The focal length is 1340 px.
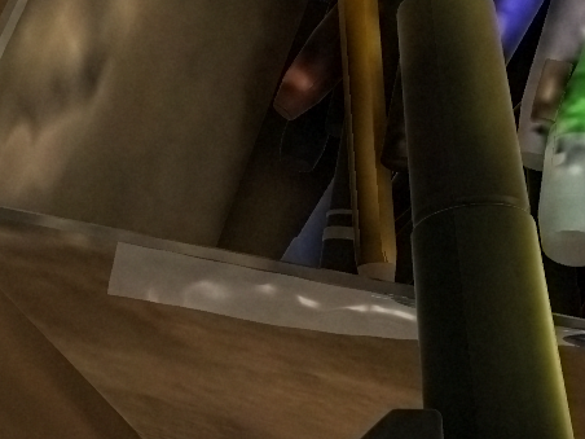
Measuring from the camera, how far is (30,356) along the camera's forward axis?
26.4 cm

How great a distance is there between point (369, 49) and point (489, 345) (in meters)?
0.13

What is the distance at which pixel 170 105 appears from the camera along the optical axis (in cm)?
22.1

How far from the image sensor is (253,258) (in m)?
0.14

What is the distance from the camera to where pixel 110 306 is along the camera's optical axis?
6.73 inches

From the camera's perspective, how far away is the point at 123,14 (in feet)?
0.64

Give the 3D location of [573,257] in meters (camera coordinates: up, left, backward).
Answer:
(-0.006, -0.043, -0.202)

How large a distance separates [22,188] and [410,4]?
69 mm

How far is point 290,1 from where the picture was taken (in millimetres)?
272

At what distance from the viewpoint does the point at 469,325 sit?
113 millimetres

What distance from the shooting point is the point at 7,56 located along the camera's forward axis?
16.4 cm

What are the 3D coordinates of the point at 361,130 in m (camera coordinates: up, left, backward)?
(0.016, -0.012, -0.234)

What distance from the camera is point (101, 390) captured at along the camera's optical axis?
0.22 m

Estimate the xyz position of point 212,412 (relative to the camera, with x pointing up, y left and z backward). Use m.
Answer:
(-0.030, 0.012, -0.212)
